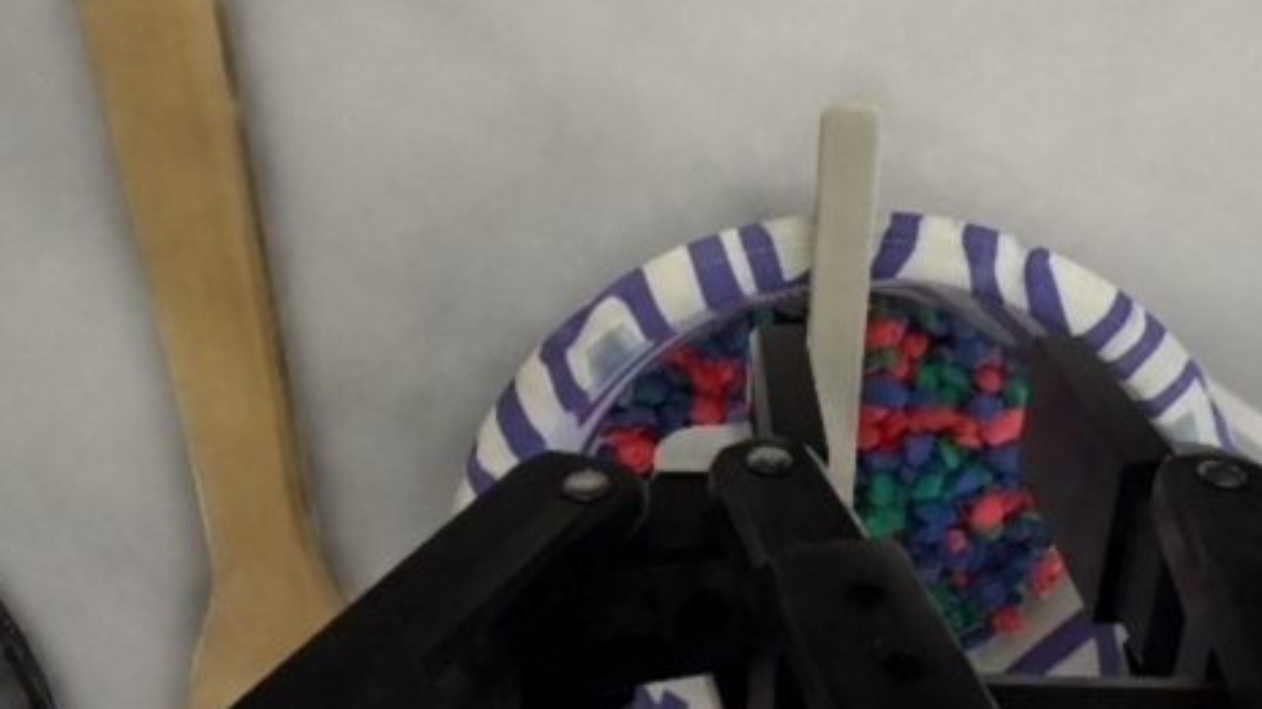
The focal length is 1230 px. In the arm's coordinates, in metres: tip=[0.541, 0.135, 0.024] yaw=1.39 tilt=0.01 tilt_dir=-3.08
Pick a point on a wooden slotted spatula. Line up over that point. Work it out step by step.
Wooden slotted spatula: at (194, 246)
Going straight down, the gripper lands at: (862, 281)
Error right in the picture ≈ -0.124 m
Error up in the picture ≈ -0.006 m (measured parallel to the ground, though from here the point appears above the landing spot)
Picture right, in the arm's axes = (cos(yaw), sin(yaw)) = (cos(1.39), sin(1.39)) = (0.180, 0.984)
Picture up, in the arm's axes = (-sin(yaw), cos(yaw)) = (-0.984, 0.180)
Move = error right × picture right + error up × picture up = -0.124 × (0.180, 0.984) + (-0.006) × (-0.984, 0.180) = (-0.016, -0.123) m
Target = tip + move = (0.541, 0.135) + (-0.016, -0.123) = (0.525, 0.012) m
Distance to move = √((-0.016)² + (-0.123)²) = 0.124 m
Lined up before moving (within 0.02 m)? 0.124 ≥ 0.02, so no
